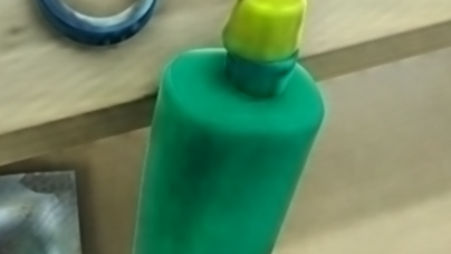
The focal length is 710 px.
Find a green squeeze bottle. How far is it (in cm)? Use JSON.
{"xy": [198, 247], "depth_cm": 21.8}
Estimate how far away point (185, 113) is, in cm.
18.5
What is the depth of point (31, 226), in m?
0.328
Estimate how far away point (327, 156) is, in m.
0.377
